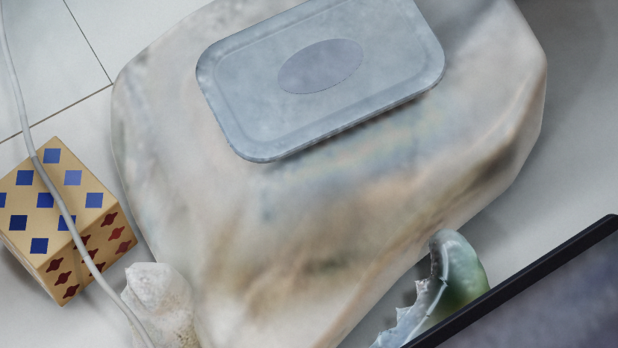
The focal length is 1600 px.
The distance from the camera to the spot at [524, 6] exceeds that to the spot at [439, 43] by 13.6 centimeters.
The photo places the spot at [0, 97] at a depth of 98.4 centimeters.
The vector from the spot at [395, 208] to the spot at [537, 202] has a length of 10.6 centimeters.
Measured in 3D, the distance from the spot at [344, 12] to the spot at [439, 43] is 5.5 centimeters.
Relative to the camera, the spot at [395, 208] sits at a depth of 85.8 centimeters.
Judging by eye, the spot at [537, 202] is 92.1 centimeters from the camera.
